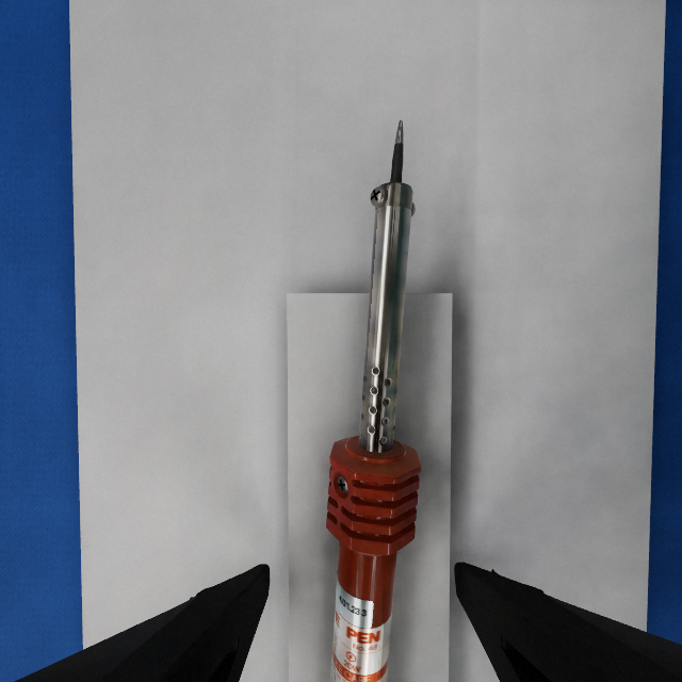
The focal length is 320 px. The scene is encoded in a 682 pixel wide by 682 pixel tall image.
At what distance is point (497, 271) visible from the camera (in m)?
0.120

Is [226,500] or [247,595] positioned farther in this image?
[226,500]

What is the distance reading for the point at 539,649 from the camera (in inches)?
2.81

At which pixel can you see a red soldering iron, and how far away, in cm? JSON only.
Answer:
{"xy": [369, 504], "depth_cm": 8.1}

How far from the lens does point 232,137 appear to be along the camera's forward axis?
119mm

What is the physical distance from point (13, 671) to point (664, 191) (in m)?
0.356

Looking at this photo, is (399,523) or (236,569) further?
(236,569)

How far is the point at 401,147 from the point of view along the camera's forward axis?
0.275 ft

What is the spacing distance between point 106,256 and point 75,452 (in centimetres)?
8.8

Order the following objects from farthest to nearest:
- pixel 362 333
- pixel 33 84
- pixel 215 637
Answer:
pixel 33 84
pixel 362 333
pixel 215 637

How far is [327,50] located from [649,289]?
15.0 centimetres

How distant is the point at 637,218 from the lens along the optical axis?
0.394 feet

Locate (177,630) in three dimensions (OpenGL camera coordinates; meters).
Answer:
(-0.034, -0.060, -0.067)

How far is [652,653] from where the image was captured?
2.29 inches

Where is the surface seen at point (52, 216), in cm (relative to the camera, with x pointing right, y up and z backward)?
(-12.4, 5.3, -13.7)

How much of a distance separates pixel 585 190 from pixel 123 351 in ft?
0.606

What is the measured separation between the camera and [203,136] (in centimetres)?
11.9

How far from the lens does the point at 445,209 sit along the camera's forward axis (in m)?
0.120
